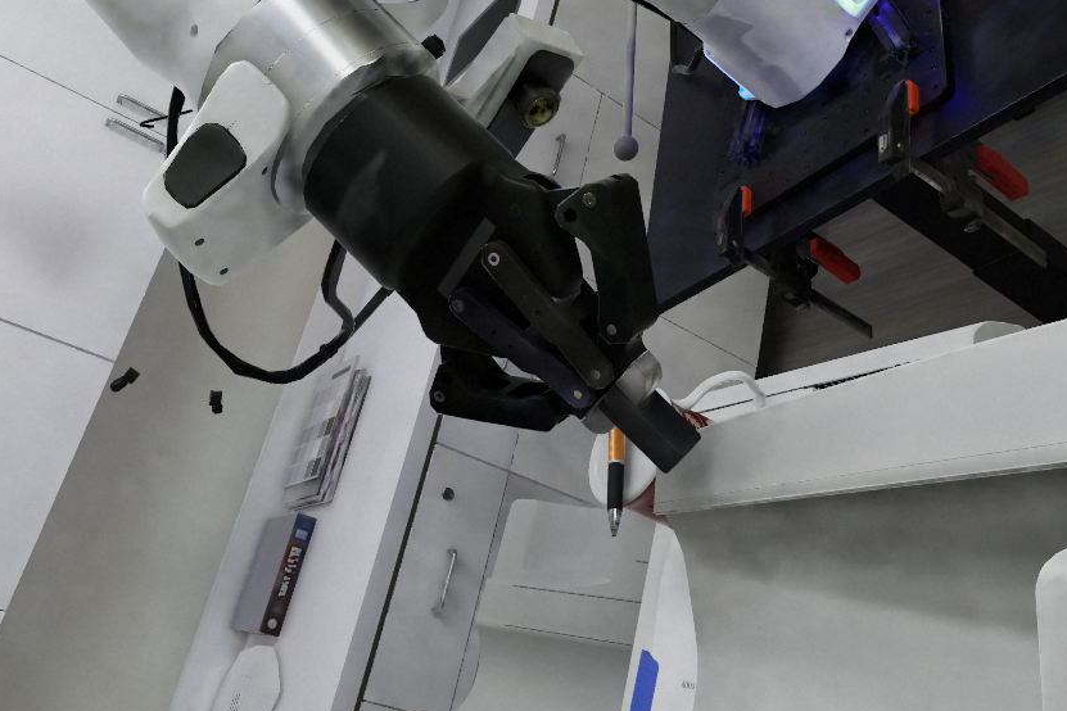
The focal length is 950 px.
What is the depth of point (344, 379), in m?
2.04
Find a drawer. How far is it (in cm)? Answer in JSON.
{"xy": [439, 534], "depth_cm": 166.9}
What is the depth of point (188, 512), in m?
2.02
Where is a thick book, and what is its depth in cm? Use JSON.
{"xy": [270, 562], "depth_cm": 194.0}
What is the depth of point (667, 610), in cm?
71.2
